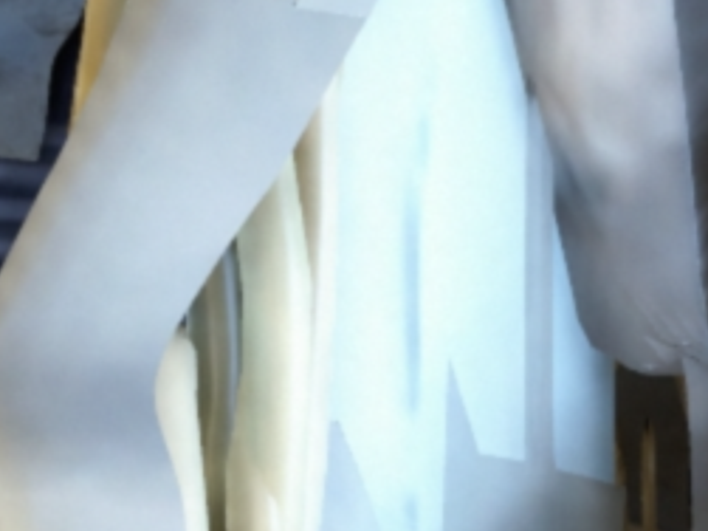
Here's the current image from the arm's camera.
For this image, determine the depth of point (x=616, y=492). (Unit: inches) Digits only.
14.2

Compare the depth of point (x=291, y=269) and point (x=49, y=235). Which is farther?
point (x=291, y=269)

Quick one: point (x=49, y=86) or point (x=407, y=512), which is farther out from the camera?
point (x=49, y=86)

Give the depth of point (x=9, y=190) relative to the camera. (Unit: inches) Digits only.
27.6

